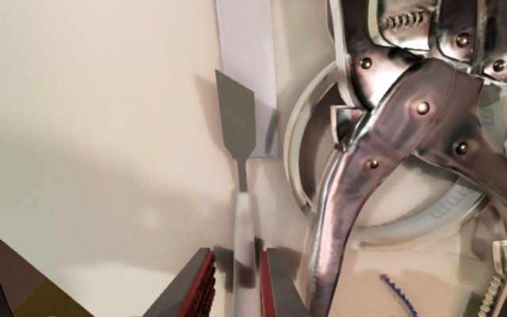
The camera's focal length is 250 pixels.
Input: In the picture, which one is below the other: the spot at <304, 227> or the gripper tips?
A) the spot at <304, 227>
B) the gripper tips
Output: B
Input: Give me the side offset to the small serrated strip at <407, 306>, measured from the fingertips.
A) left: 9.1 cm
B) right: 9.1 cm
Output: B
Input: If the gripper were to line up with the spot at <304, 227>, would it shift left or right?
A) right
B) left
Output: A
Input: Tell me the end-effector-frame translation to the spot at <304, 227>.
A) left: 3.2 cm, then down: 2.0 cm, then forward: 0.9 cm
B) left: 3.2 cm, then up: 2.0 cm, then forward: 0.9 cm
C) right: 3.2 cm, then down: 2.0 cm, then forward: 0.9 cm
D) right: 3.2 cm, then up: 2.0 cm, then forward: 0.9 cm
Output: D
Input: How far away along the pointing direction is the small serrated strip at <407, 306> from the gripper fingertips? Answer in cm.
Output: 2.1 cm.
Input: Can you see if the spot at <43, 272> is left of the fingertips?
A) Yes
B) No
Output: A
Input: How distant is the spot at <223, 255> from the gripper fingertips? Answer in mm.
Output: 17 mm.
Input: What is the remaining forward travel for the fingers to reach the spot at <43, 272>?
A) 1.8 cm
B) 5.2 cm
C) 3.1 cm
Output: A
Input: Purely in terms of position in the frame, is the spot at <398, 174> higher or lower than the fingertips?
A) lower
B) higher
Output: B
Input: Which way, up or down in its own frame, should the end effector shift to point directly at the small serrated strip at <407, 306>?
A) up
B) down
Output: B
